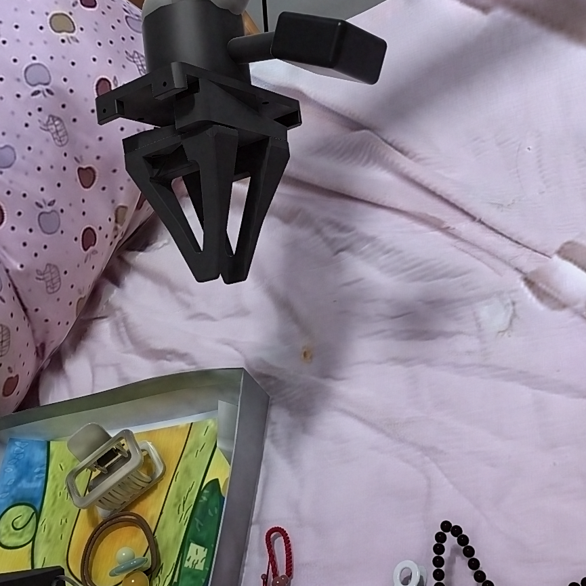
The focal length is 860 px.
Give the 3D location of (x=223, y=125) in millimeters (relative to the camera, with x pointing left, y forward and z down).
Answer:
(35, 439, -85)

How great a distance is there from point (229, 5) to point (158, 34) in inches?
1.63

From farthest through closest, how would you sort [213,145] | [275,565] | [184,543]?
1. [184,543]
2. [275,565]
3. [213,145]

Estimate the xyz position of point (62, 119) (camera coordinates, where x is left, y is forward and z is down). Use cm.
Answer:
(18.4, 69.4, -13.9)

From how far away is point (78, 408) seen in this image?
65.1cm

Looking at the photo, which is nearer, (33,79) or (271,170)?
(271,170)

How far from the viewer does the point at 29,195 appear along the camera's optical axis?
67.2 cm

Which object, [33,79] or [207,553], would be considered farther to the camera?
[33,79]

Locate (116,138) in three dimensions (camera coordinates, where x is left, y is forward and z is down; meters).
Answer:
(0.146, 0.715, -0.127)

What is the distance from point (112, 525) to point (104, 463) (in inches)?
1.66

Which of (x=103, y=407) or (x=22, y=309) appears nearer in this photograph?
(x=103, y=407)

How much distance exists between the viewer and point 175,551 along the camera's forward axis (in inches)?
21.55

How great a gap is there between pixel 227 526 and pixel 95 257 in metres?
0.308

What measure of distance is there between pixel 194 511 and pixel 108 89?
1.165 ft

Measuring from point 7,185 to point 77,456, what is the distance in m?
0.218

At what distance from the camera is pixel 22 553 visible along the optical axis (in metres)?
0.616

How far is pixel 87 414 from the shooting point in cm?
65.4

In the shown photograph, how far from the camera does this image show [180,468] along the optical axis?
589mm

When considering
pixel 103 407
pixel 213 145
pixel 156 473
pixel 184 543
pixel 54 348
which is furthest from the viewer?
pixel 54 348

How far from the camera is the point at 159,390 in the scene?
2.034 ft

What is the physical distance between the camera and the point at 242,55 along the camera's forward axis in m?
0.455

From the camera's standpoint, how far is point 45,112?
683 millimetres

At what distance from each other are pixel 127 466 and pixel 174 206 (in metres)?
0.197
